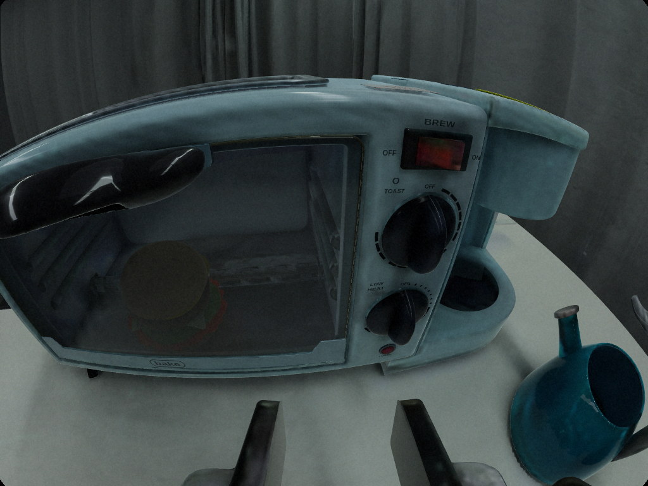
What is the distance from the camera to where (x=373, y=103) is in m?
0.086

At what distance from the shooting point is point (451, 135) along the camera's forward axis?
93 mm

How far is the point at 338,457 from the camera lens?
0.151 metres

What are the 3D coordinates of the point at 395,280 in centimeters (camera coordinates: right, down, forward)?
(3.6, 1.9, 13.6)

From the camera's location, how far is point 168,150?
7.2cm

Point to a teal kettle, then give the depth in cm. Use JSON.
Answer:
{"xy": [550, 428], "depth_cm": 11.3}

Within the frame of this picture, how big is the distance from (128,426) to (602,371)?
0.420 metres

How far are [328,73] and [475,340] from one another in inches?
71.54

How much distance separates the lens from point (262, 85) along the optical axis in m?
0.094

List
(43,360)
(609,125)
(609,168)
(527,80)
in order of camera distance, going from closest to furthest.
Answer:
(43,360) < (609,125) < (609,168) < (527,80)

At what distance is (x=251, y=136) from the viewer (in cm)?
8.6

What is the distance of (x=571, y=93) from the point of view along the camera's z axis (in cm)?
36.5

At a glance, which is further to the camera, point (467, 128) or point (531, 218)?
point (531, 218)

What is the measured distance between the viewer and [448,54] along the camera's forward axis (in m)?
0.726

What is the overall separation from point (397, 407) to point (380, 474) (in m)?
0.130

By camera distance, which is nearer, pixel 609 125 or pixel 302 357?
pixel 302 357

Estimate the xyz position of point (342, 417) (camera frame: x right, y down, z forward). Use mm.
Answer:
(13, 130, 178)

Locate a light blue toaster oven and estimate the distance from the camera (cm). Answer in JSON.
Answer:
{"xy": [375, 250], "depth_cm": 12.3}

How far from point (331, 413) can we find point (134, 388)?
17.2 cm
